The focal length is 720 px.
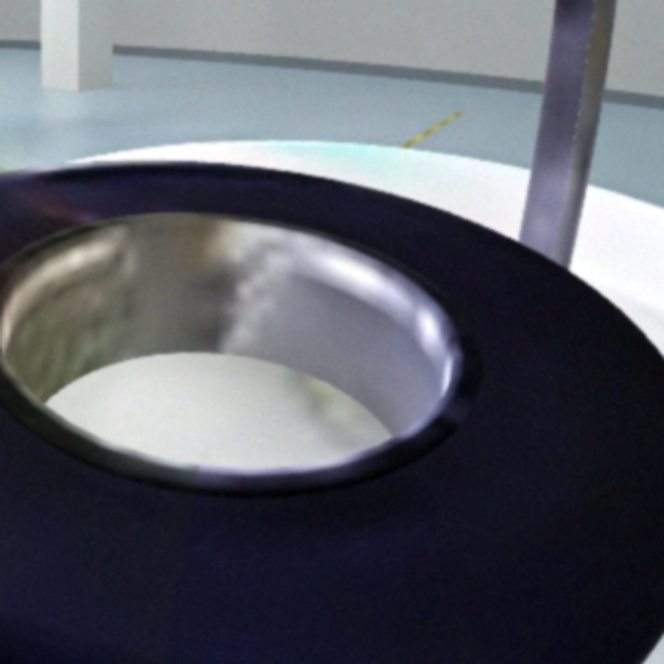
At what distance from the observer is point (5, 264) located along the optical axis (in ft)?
0.21

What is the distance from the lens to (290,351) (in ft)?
0.29

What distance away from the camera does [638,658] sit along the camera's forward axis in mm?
37

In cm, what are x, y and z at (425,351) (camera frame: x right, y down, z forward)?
(0.9, 0.2, 7.1)

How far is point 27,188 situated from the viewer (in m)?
0.08

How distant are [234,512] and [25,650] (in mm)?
16

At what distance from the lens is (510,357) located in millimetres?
64

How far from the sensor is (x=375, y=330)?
0.08 m

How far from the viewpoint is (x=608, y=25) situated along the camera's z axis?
0.245 ft

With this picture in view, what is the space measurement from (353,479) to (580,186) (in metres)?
0.06

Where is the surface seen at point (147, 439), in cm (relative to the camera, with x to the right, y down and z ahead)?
(-1.9, 1.2, 7.4)

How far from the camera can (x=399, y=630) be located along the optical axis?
0.04 metres

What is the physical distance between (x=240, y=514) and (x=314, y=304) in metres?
0.04

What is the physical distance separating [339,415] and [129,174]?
1.60 inches
